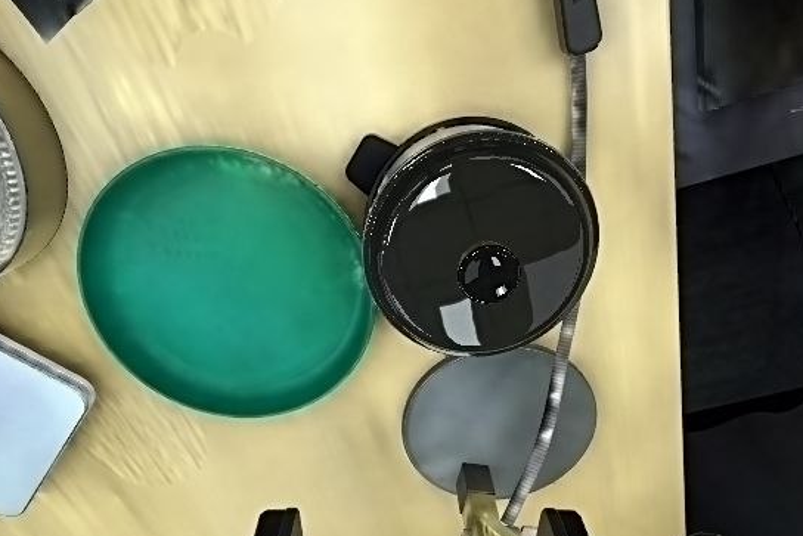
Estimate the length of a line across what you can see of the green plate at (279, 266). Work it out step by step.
Real size ≈ 18.5 cm
Opposite edges: (193, 146), (254, 417)
Size in the image = √((254 − 193)² + (417 − 146)²) = 278 px
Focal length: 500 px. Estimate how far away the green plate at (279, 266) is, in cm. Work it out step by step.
Distance from the camera = focal length × real size ÷ size in the image = 500 × 18.5 ÷ 278 = 33.3 cm
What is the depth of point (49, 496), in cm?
42.0
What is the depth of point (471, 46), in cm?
27.2
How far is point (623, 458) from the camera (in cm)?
40.9
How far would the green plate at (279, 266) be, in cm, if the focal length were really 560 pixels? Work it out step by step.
Distance from the camera = focal length × real size ÷ size in the image = 560 × 18.5 ÷ 278 = 37.3 cm
